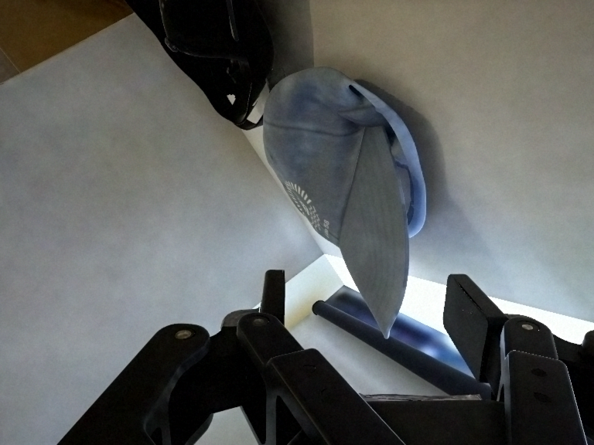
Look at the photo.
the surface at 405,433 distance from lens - 0.081m
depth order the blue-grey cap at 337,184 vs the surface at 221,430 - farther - The surface at 221,430
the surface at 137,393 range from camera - 0.087m
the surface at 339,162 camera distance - 0.315m
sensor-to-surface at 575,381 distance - 0.111m
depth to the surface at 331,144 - 0.317m
